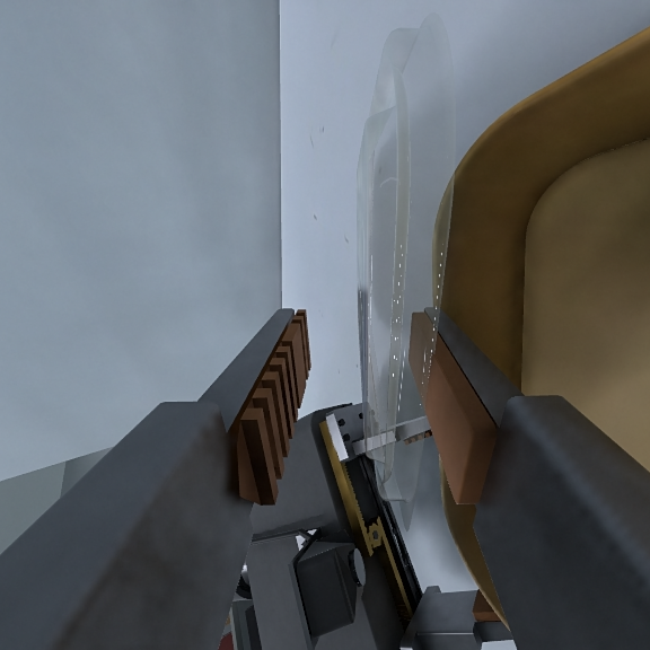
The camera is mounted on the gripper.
claw alignment to the surface at (198, 137) (inches; use signs: + is right and down): -6.9, -3.8
left or right from the fingertips to the surface at (642, 266): right
the surface at (539, 95) fingertip range (inches): 2.6
the surface at (198, 137) approach depth from the gripper tips (inches): 12.3
